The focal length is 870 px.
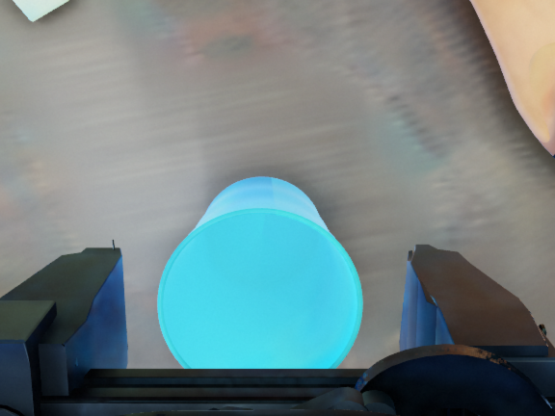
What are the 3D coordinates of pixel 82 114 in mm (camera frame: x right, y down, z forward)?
(-50, -24, 225)

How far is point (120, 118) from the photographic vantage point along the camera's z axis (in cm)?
22.6

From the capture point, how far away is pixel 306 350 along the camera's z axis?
199 millimetres

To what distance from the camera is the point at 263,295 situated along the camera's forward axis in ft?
0.756

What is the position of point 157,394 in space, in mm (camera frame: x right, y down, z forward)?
(-17, 27, 126)

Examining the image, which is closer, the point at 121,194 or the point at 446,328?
the point at 446,328

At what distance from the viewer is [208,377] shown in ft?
0.430

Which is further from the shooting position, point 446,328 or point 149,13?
point 149,13

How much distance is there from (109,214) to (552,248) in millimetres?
121

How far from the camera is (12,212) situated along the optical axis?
232 millimetres

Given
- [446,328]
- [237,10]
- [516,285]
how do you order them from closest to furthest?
[446,328] < [237,10] < [516,285]

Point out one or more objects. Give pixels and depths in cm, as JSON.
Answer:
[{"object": "blue cup", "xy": [213, 301], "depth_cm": 21.6}]

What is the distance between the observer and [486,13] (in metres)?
0.210

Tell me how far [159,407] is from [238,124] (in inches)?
4.49

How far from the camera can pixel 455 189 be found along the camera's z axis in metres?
0.232

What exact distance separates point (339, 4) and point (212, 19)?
1.27 inches

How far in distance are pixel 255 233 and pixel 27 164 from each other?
63 millimetres

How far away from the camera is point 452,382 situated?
4.49 inches
